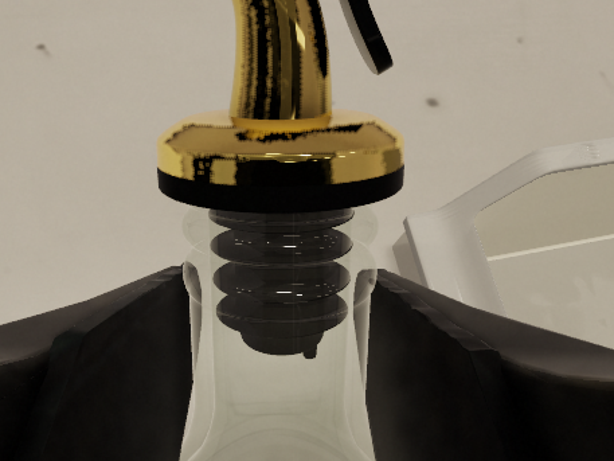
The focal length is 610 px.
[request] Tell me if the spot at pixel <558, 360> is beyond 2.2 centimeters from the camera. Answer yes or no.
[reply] Yes
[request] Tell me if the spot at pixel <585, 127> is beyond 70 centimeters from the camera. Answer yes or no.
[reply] No
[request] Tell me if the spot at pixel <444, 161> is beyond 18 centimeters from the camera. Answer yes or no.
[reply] Yes
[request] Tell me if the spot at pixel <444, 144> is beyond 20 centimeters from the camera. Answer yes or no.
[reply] Yes
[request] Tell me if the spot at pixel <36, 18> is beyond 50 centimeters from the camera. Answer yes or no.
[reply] No
